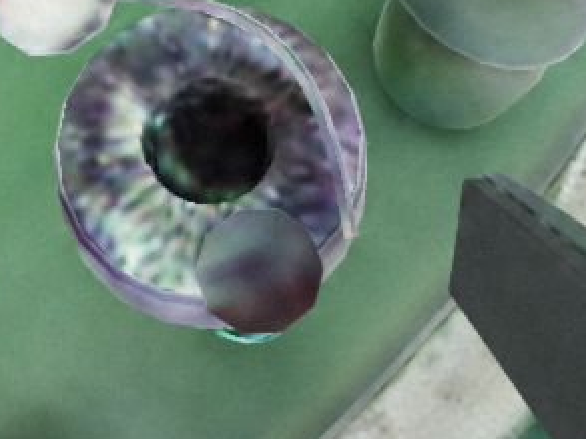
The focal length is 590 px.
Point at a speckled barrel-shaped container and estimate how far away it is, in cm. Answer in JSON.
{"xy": [169, 121], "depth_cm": 8.9}
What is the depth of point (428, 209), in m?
0.177
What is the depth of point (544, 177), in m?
0.180
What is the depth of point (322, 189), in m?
0.078
